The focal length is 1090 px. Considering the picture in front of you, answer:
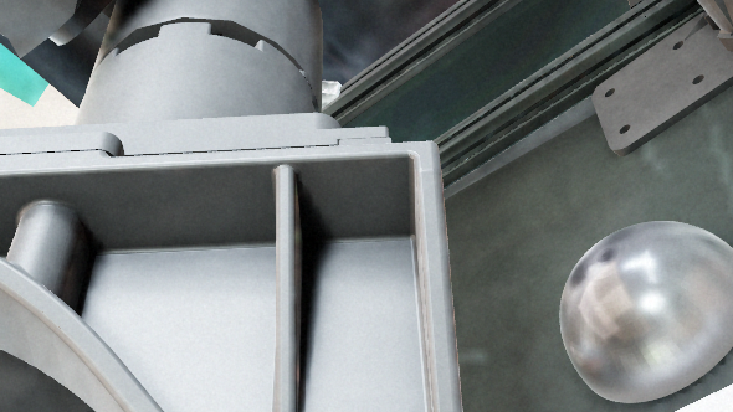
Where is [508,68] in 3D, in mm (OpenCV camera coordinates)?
(87, -84, 668)

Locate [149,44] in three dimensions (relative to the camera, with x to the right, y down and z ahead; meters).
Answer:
(-0.048, -0.036, 0.238)

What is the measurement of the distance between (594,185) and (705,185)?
6.6 centimetres

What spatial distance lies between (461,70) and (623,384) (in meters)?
0.365

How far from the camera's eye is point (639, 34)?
21.73 inches

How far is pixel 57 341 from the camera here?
0.508 feet

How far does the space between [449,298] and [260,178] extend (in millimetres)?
37

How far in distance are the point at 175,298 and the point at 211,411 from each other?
0.93 inches

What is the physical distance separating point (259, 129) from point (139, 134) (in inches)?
0.83

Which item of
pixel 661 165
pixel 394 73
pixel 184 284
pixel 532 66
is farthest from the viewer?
pixel 394 73

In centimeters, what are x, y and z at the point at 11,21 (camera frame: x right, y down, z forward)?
(-7.9, -4.1, 24.2)

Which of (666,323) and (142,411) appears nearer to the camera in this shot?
(142,411)

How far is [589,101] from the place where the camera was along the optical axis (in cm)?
57.0

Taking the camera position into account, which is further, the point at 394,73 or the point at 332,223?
the point at 394,73

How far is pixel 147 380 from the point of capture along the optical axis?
158 millimetres

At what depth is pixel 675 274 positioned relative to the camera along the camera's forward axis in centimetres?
37.8

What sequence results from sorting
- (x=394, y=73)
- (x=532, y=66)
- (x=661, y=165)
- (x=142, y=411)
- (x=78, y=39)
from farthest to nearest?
(x=78, y=39) → (x=394, y=73) → (x=532, y=66) → (x=661, y=165) → (x=142, y=411)

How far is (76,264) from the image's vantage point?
6.67 inches

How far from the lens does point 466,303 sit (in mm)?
513

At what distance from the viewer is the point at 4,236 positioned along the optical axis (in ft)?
0.578

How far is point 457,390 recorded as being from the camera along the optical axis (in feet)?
0.484

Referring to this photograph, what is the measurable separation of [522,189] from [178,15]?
33.1 centimetres
